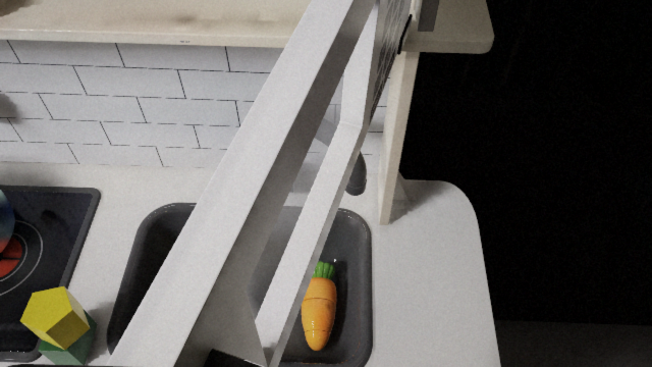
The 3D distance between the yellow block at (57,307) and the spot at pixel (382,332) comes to 0.277m.
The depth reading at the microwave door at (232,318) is 0.120m.
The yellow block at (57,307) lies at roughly 0.416m from the camera.
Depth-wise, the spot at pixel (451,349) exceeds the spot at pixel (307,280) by 0.254m.
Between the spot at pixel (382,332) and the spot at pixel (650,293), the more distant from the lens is the spot at pixel (650,293).
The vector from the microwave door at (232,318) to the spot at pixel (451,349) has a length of 0.398m.
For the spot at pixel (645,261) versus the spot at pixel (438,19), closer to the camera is the spot at pixel (438,19).
